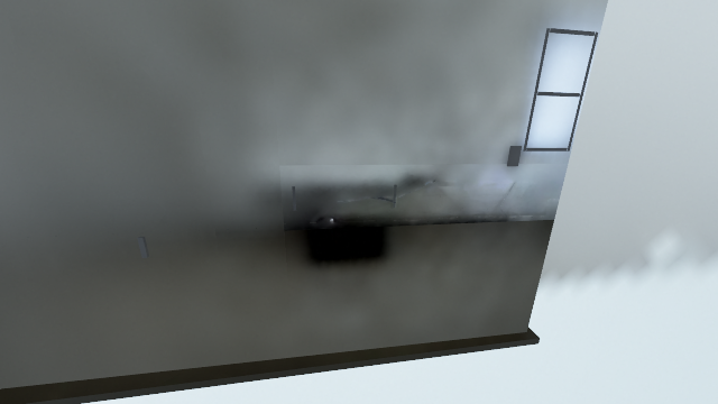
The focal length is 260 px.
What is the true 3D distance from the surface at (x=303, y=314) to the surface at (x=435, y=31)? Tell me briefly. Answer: Going straight from the surface at (x=303, y=314) to the surface at (x=435, y=31) covers 1.7 m.
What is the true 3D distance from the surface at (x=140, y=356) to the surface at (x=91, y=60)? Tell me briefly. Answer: Going straight from the surface at (x=140, y=356) to the surface at (x=91, y=60) covers 1.5 m.
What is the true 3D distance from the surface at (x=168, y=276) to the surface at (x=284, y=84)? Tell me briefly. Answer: Going straight from the surface at (x=168, y=276) to the surface at (x=284, y=84) covers 1.2 m.
